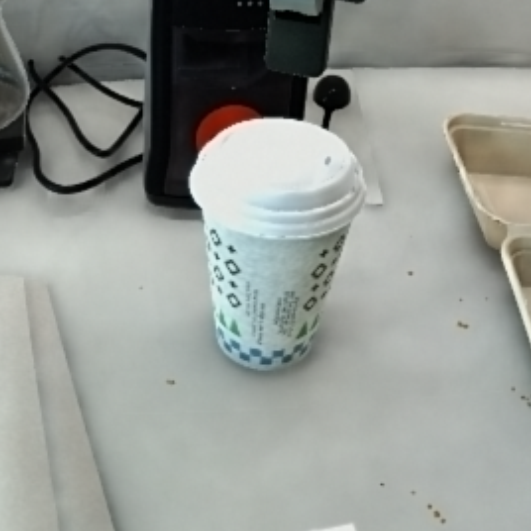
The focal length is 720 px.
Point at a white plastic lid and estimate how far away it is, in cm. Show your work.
Position in the image: (306, 161)
Endpoints: (190, 178), (362, 178)
Size in pixels = 362 - 190 = 172 px
True size ~ 8.8 cm
Distance from the camera = focal length * true size / size in pixels = 720 * 8.8 / 172 = 36.8 cm
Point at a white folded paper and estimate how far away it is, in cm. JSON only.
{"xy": [4, 492], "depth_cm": 33.0}
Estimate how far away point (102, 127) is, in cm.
63.3
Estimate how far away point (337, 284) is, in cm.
49.2
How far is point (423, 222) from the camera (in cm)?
55.4
